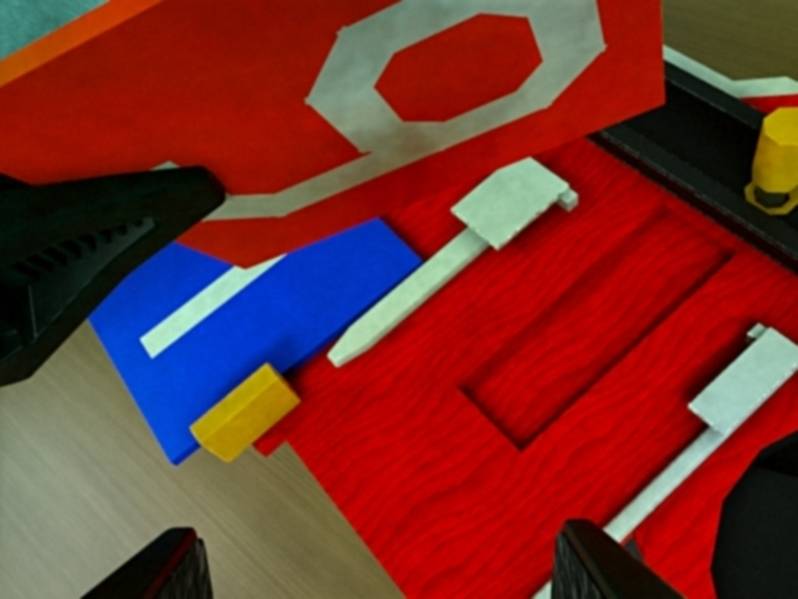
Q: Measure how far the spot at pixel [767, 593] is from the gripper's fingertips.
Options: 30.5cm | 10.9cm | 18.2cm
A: 18.2cm
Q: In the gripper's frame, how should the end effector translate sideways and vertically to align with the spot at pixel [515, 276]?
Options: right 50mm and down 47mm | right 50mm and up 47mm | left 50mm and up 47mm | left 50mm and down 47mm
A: right 50mm and down 47mm
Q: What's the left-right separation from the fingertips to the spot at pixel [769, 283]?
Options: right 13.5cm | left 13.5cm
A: right 13.5cm
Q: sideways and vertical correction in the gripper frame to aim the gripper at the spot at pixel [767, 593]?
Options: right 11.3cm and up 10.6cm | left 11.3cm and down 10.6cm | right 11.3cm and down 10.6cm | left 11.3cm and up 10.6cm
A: right 11.3cm and down 10.6cm
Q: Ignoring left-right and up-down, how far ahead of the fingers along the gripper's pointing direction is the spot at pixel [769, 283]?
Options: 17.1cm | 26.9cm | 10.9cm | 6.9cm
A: 17.1cm
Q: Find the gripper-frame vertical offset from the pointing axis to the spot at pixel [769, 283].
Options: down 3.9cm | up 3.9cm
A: down 3.9cm
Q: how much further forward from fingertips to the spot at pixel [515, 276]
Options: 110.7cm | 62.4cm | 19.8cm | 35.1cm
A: 19.8cm
